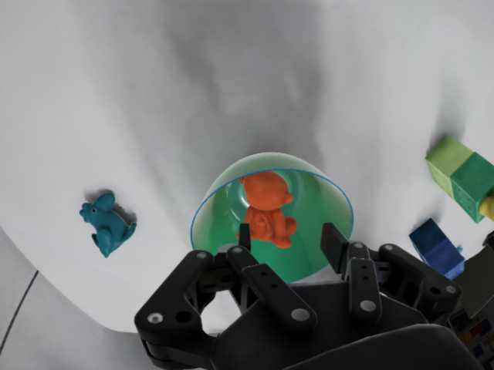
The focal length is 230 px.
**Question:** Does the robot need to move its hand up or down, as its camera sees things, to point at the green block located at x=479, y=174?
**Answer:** up

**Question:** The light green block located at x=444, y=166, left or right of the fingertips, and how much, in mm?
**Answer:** right by 227 mm

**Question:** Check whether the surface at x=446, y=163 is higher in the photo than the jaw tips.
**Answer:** yes

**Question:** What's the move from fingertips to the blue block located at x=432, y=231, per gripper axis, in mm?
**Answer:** right by 291 mm; down by 76 mm; forward by 120 mm

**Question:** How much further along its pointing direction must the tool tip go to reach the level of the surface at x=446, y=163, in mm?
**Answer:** 65 mm

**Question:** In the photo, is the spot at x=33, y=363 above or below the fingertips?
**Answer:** below

